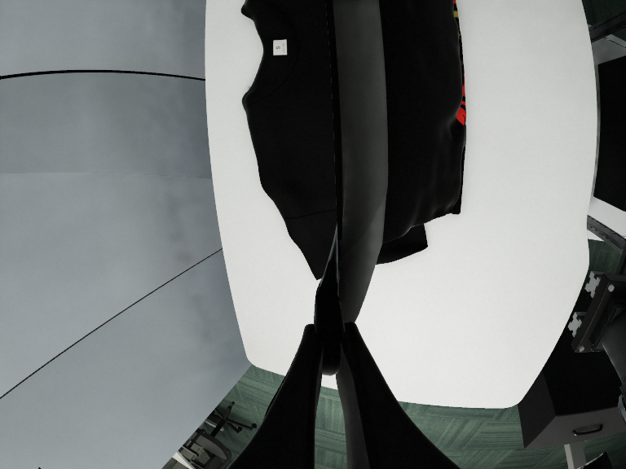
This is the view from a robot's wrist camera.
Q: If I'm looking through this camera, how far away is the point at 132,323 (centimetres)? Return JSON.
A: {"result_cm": 37.0}
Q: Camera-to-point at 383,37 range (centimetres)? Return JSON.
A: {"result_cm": 16.9}
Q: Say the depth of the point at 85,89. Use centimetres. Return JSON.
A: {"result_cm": 26.0}
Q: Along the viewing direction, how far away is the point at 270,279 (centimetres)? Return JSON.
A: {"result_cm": 45.0}
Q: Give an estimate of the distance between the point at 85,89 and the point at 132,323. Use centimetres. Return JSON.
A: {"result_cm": 38.6}
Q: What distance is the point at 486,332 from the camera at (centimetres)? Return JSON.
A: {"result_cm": 34.2}
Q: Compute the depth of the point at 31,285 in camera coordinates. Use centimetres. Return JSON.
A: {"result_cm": 20.9}
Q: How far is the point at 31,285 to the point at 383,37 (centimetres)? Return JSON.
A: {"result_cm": 48.0}
